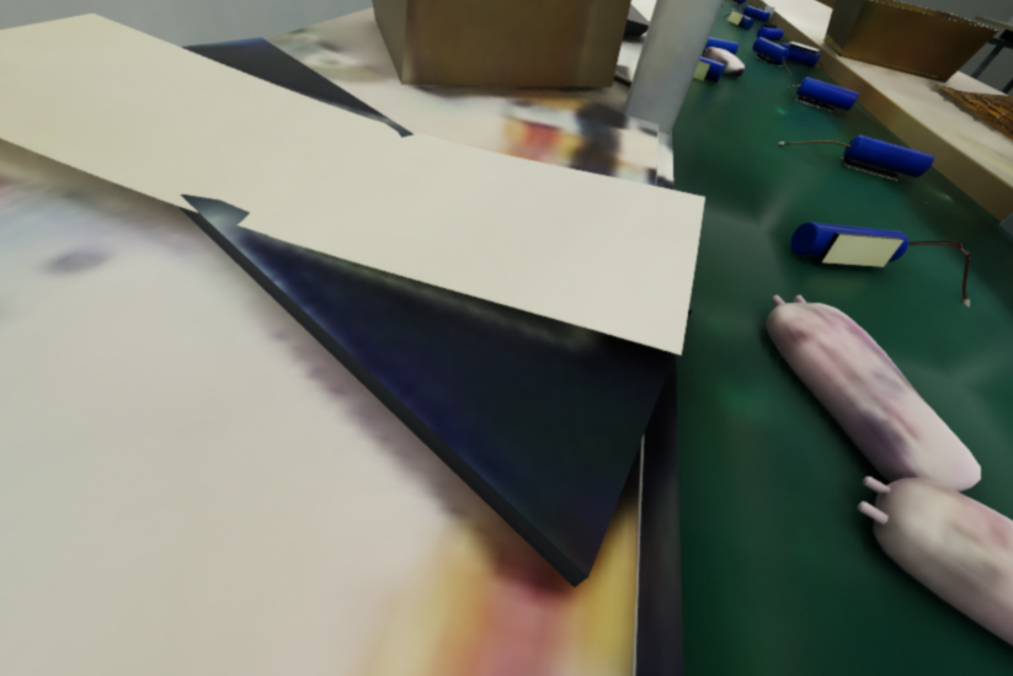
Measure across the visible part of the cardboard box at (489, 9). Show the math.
Physical size ≈ 20.5 cm
Endpoints: (373, 8), (628, 12)
Apparent size = √((628 - 373)² + (12 - 8)²) = 255 px
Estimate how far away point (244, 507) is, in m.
0.088
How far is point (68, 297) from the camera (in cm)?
11.7
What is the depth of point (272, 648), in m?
0.073
